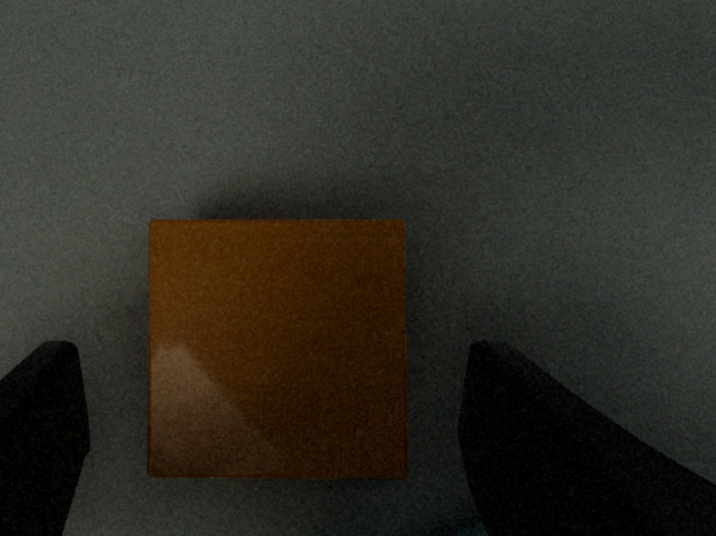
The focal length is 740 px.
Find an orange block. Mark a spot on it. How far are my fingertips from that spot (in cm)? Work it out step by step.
Where the fingertips would meet: at (275, 384), depth ≈ 12.6 cm
Orange block: at (313, 309), depth ≈ 11.2 cm
Forward = object depth - fingertip depth = 11.2 - 12.6 = -1.4 cm
Right of the fingertips ≈ 0.5 cm
Down from the fingertips ≈ -1.4 cm
Straight-line distance = √(forward² + right² + down²) = √((-1.4)² + 0.5² + (-1.4)²) = 2.0 cm
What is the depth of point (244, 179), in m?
0.15
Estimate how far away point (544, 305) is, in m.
0.15
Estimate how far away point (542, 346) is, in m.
0.15
